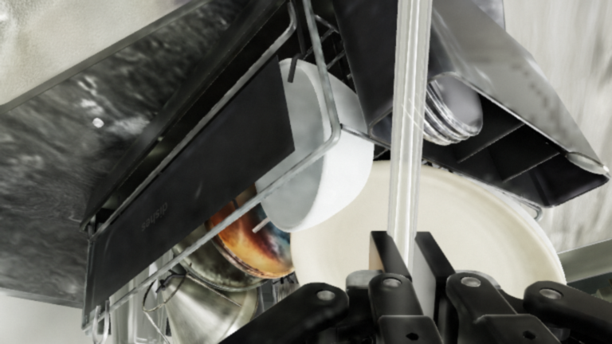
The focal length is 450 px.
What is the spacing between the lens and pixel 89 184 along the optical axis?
538 millimetres

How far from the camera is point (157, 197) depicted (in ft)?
1.31

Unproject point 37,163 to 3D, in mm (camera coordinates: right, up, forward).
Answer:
(-291, 9, 487)

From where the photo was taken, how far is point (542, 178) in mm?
421

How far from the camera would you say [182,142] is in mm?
382

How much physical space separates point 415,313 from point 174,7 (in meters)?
0.34

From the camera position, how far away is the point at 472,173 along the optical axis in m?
0.33

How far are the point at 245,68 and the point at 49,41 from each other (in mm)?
199

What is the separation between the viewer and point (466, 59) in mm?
253

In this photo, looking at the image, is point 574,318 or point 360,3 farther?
point 360,3

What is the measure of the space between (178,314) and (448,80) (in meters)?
0.30

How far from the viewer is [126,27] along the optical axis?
0.39 m

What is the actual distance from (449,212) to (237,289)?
0.20m

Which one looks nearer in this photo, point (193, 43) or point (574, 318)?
point (574, 318)

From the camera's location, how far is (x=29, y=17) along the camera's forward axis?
46.2 centimetres

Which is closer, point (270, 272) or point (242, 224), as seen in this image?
point (270, 272)

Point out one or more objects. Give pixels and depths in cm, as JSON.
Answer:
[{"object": "clear straw", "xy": [412, 18], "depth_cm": 13.7}, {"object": "dish rack", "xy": [227, 141], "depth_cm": 32.7}]

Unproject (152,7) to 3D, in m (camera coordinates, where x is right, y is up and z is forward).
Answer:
(-0.130, 0.139, 0.380)
